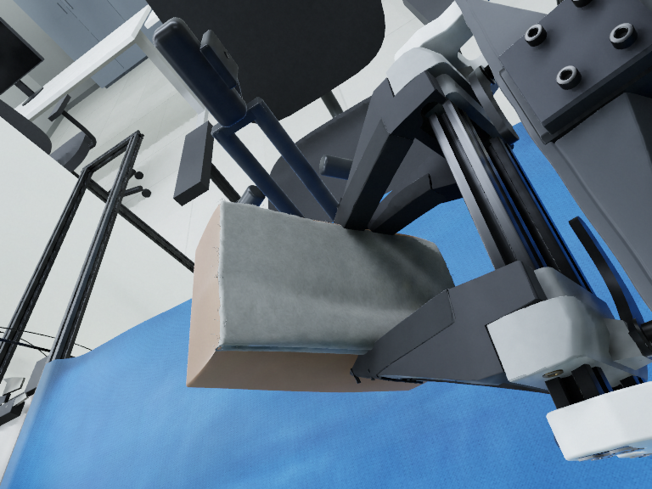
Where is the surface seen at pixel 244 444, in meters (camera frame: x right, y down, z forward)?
(-0.071, 0.173, 0.376)

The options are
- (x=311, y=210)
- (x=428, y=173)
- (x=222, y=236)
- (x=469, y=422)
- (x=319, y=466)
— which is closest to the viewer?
(x=222, y=236)

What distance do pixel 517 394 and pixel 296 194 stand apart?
81.5cm

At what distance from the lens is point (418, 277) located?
18.3 cm

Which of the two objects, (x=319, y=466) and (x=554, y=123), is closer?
(x=554, y=123)

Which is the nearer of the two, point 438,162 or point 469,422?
point 438,162

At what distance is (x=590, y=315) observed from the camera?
3.88 inches

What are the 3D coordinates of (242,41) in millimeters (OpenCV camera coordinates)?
(-198, -480, 1026)

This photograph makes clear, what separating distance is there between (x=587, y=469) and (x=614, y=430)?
8.14 inches

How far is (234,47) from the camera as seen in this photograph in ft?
3.39

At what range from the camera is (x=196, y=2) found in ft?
3.20

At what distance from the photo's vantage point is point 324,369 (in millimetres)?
160

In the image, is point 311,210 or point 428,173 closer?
point 428,173

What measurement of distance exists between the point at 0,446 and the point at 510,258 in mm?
708

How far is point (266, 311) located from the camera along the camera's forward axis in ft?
0.46

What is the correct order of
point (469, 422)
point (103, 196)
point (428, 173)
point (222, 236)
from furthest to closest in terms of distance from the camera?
point (103, 196), point (469, 422), point (428, 173), point (222, 236)

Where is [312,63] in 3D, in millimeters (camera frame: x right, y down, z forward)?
(-32, -444, 1063)

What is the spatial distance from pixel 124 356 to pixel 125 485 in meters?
0.17

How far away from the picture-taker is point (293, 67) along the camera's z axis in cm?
106.6

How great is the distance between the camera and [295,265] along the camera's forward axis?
0.515ft

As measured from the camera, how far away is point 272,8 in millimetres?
991

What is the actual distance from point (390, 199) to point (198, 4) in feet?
3.27

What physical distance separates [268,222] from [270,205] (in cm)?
92.8
